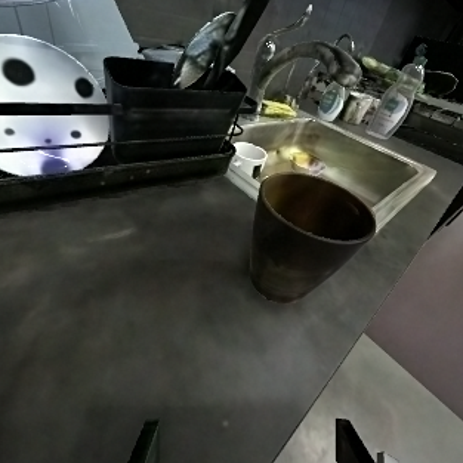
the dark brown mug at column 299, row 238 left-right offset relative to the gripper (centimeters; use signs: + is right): +4
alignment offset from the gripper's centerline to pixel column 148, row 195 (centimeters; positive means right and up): [-12, +14]
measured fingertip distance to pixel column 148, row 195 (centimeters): 27
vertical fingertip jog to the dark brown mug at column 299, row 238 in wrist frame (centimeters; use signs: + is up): +9
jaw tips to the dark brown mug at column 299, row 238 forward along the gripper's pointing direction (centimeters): 4
